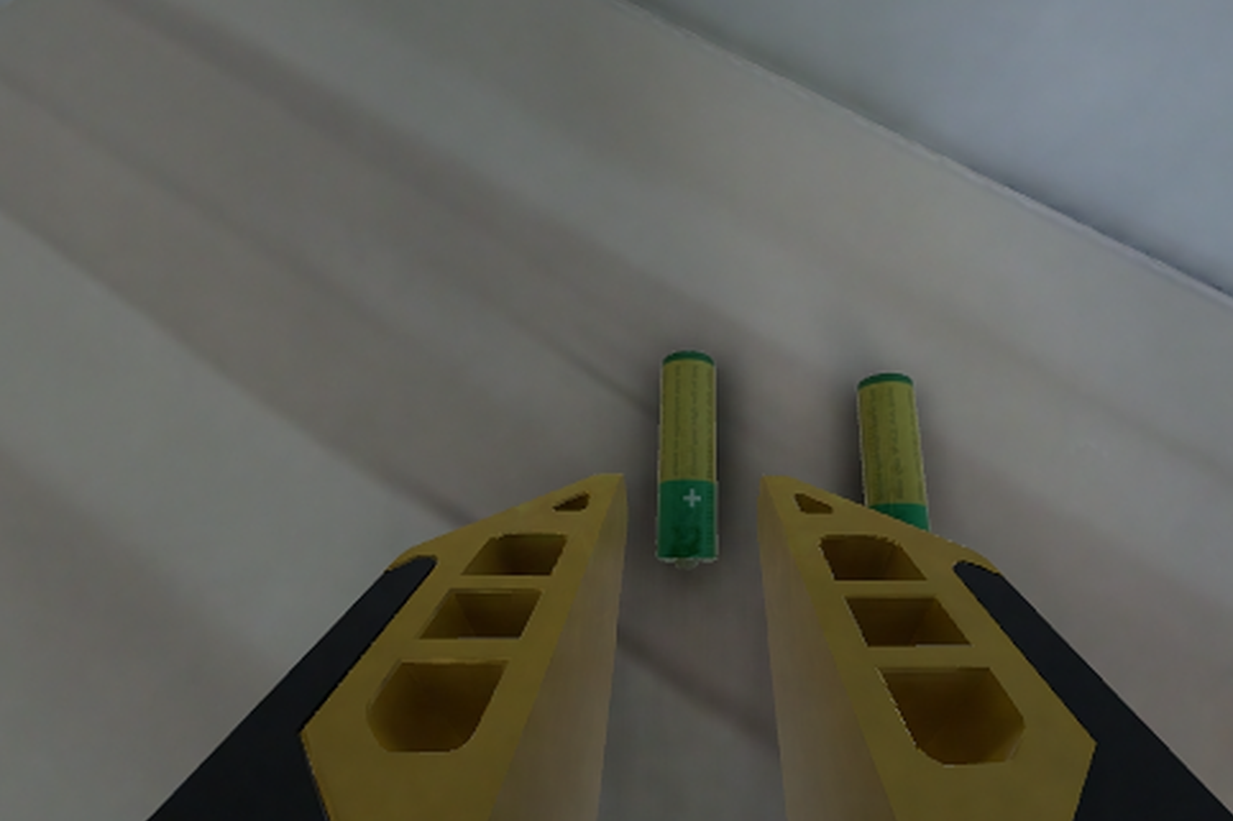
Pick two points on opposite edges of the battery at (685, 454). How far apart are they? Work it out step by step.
Real size ≈ 5.0 cm
Edge pixels: (685, 351), (685, 567)
Apparent size = 567 - 351 = 216 px
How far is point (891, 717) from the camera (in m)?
0.047
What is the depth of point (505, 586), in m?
0.064
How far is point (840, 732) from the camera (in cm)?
5.2
